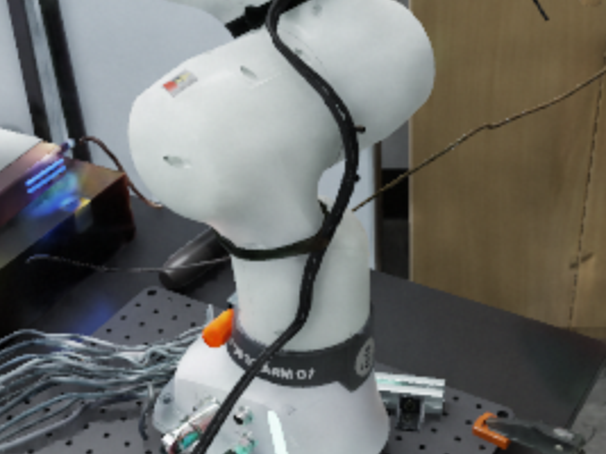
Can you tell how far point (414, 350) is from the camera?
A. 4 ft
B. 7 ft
A
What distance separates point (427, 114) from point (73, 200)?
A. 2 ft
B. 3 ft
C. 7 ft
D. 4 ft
B
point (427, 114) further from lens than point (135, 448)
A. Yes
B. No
A
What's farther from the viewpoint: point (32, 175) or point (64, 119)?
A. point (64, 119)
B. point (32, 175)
A
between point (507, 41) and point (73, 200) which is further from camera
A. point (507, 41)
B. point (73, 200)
A
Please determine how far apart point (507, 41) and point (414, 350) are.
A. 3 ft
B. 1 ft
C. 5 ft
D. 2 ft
A
